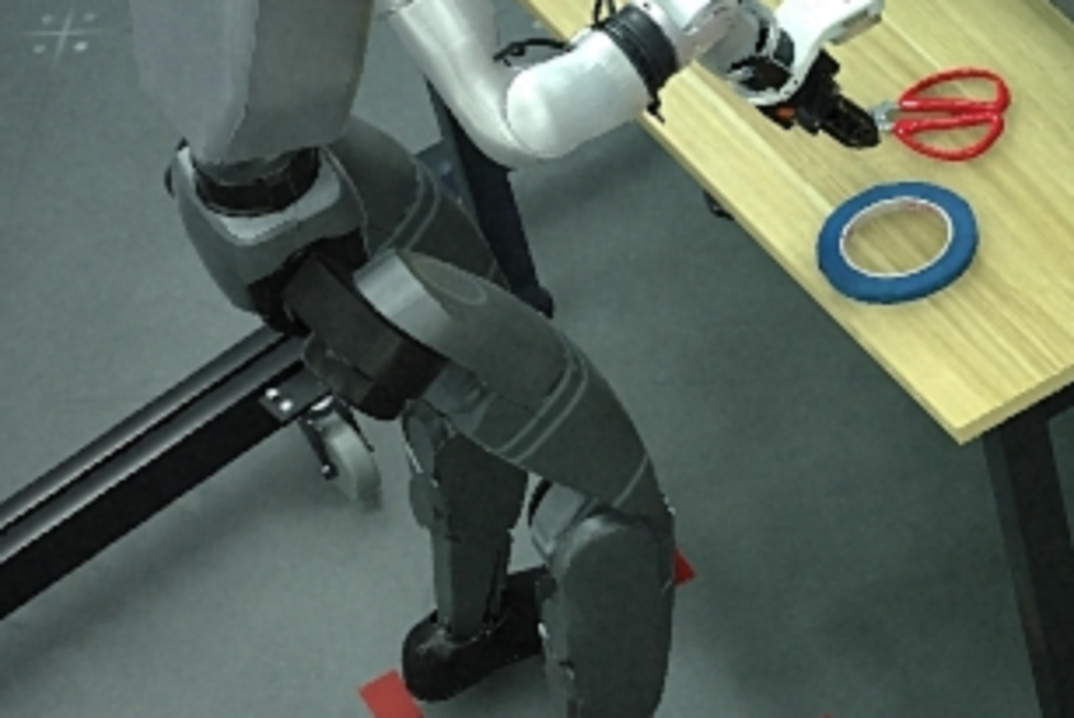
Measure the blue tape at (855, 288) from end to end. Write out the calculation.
True span ≈ 12.0 cm
Edge pixels: (815, 243), (978, 243)
Span in pixels = 978 - 815 = 163 px
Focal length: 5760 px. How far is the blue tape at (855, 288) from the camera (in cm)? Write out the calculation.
Depth = focal length · true span / span in pixels = 5760 · 12.0 / 163 = 424.0 cm
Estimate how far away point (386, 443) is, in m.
5.039
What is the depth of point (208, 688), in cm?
487.8
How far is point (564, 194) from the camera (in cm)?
521.5
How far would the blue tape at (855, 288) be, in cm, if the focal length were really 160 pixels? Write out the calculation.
Depth = focal length · true span / span in pixels = 160 · 12.0 / 163 = 11.8 cm
